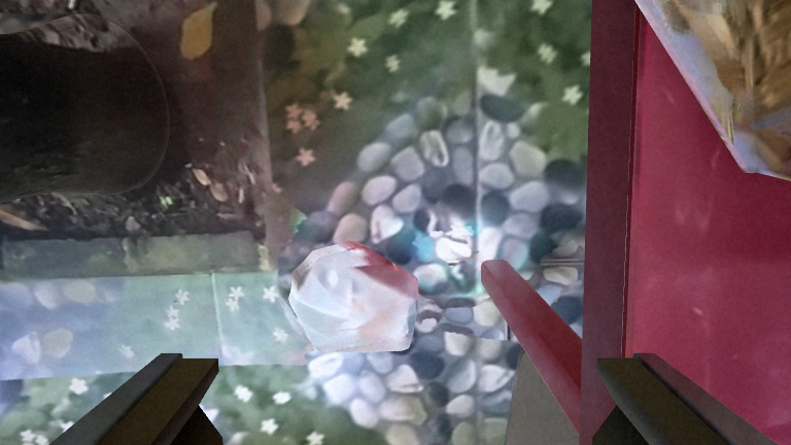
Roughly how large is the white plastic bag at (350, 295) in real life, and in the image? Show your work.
Actual size ≈ 15.9 cm
Edge pixels: (289, 294), (417, 298)
Size in the image = √((417 - 289)² + (298 - 294)²) = 128 px
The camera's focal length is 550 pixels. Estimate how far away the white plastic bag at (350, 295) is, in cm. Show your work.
Depth = focal length × actual size / size in the image = 550 × 15.9 / 128 = 68.3 cm
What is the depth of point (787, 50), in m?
0.172
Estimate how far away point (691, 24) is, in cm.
18.8
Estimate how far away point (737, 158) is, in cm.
19.8
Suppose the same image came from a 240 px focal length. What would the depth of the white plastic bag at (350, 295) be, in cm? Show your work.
Depth = focal length × actual size / size in the image = 240 × 15.9 / 128 = 29.8 cm
